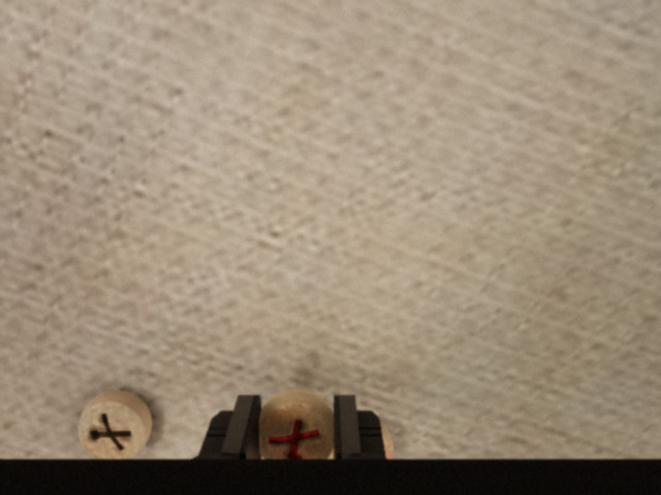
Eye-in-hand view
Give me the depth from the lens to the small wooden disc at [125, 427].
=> I'd estimate 248 mm.
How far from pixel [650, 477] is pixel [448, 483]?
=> Looks like 16 mm.
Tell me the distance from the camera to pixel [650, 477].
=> About 53 mm.
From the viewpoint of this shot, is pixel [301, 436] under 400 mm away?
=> yes
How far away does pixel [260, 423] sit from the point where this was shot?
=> I'd say 212 mm.
